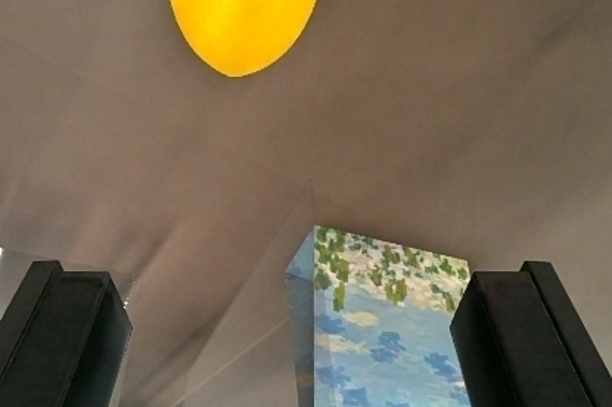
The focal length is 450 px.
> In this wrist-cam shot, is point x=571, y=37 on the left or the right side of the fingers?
Right!
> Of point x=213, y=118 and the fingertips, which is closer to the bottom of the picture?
The fingertips are closer to the bottom edge than point x=213, y=118.
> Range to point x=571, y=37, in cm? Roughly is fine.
Looks like 21 cm.
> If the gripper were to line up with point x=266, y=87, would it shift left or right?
Easy: left.
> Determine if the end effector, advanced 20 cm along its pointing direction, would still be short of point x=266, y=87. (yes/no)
no
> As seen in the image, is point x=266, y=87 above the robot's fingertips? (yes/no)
Yes.
